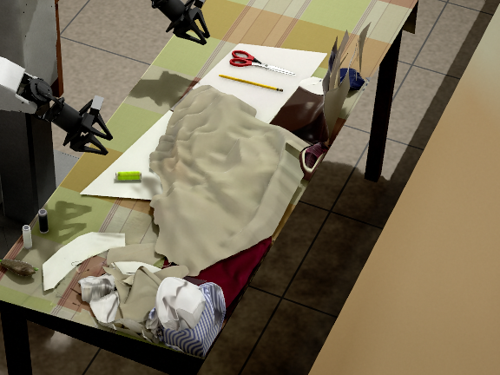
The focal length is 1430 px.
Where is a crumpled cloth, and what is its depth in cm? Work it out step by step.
Position in the image: (184, 301)
Edge pixels: (154, 302), (200, 319)
Size in the image = sqrt((200 - 154)**2 + (319 - 302)**2) = 49 px
Actual size ~ 11.3 cm
Depth = focal length * actual size / size in the image = 1430 * 11.3 / 49 = 329.8 cm
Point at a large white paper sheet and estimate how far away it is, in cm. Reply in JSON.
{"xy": [295, 61], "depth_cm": 390.2}
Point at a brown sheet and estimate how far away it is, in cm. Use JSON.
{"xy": [310, 113], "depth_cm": 373.6}
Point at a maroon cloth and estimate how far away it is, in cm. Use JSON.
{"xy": [237, 266], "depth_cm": 335.0}
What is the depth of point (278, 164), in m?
3.514
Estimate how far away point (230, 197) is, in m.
3.471
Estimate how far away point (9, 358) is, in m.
3.509
